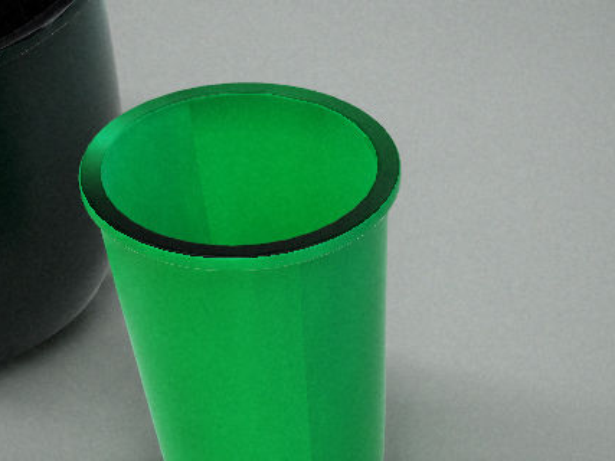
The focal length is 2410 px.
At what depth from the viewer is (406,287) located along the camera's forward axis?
1.847 ft

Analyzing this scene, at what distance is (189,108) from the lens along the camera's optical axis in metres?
0.488

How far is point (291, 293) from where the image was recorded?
0.453m

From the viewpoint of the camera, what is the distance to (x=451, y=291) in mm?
561

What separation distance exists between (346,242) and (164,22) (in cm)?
23.0

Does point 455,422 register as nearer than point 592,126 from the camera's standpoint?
Yes

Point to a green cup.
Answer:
[186, 188]

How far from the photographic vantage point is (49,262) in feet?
1.747

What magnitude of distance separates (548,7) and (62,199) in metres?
0.188

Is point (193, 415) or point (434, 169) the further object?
point (434, 169)

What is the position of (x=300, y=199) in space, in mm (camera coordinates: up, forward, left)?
(6, 499, 1)

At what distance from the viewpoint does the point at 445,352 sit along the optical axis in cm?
54.3

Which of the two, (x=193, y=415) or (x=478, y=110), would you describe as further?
(x=478, y=110)

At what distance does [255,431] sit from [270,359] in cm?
2.0

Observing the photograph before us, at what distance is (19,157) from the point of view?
20.13 inches

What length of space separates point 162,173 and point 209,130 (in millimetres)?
13

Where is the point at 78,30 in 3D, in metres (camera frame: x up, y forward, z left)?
(0.043, 0.518, 0.049)

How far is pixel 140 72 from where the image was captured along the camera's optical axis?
64.5 cm
